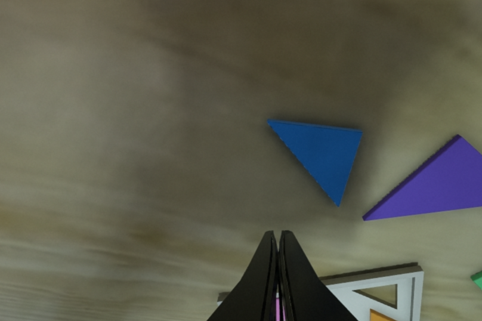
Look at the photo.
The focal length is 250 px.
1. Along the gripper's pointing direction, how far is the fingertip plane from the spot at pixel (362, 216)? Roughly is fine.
Roughly 3 cm
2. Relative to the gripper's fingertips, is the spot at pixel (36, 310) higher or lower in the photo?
Lower
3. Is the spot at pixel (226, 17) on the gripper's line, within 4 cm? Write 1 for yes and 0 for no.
0
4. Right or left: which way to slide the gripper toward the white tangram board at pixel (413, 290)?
Right
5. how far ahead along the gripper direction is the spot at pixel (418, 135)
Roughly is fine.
Roughly 3 cm
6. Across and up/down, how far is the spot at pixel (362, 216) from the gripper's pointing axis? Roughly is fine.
Right: 5 cm; down: 1 cm
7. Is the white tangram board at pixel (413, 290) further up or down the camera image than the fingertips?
Down
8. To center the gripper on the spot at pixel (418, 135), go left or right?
Right
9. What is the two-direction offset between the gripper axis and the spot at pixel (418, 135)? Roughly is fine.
Right: 6 cm; up: 3 cm
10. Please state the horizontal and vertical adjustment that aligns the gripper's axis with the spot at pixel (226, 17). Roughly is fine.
Left: 2 cm; up: 8 cm
